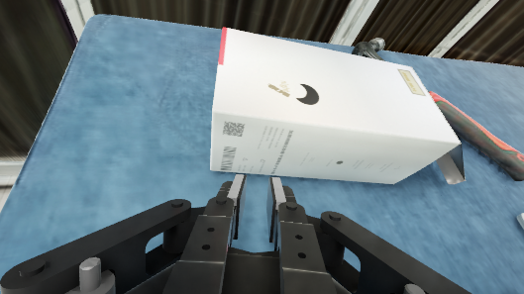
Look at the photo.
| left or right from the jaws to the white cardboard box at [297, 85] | Right. |
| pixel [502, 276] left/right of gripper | Right. |
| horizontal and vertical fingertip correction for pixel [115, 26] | 7.2 inches to the left, 5.7 inches up. |
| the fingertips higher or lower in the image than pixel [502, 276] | Higher. |
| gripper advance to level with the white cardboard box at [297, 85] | 2.1 inches. |
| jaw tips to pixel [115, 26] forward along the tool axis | 6.8 inches. |
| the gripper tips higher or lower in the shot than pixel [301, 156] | Lower. |
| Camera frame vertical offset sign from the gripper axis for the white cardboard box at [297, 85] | Up. |
